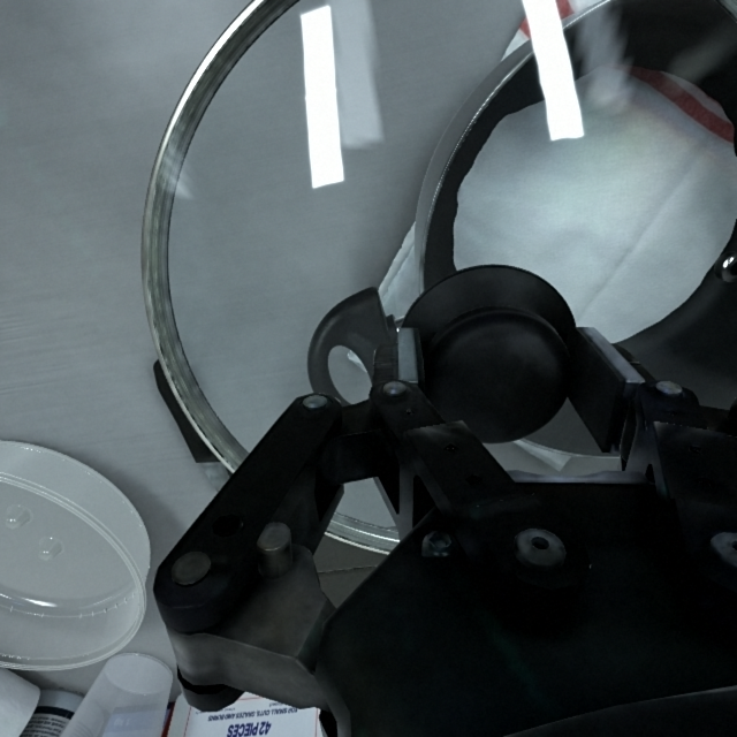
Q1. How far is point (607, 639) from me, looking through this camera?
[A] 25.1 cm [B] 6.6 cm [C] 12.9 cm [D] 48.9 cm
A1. [B]

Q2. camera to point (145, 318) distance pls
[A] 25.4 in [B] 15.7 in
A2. [B]

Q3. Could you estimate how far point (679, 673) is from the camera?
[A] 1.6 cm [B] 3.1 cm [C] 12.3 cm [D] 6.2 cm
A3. [D]

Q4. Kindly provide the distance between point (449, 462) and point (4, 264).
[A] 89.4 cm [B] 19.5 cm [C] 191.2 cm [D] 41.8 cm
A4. [D]

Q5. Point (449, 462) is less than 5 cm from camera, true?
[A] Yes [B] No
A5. [B]

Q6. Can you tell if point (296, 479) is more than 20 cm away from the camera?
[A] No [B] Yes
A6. [A]

